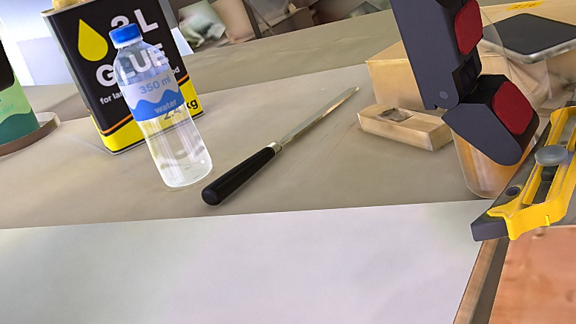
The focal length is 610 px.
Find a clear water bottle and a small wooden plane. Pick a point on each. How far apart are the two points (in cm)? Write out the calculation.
Clear water bottle: pixel (167, 130), depth ≈ 74.3 cm
Small wooden plane: pixel (397, 122), depth ≈ 69.5 cm
Gap across the image ≈ 27.6 cm
Depth gap = 74.3 - 69.5 = 4.8 cm
Straight-line distance = sqrt(gap across the image^2 + depth gap^2) = sqrt(27.6^2 + 4.8^2) = 28.0 cm
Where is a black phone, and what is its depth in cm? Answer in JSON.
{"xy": [534, 45], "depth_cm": 62.0}
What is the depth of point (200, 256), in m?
0.534
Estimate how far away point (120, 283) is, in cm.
53.2
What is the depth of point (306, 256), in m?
0.482
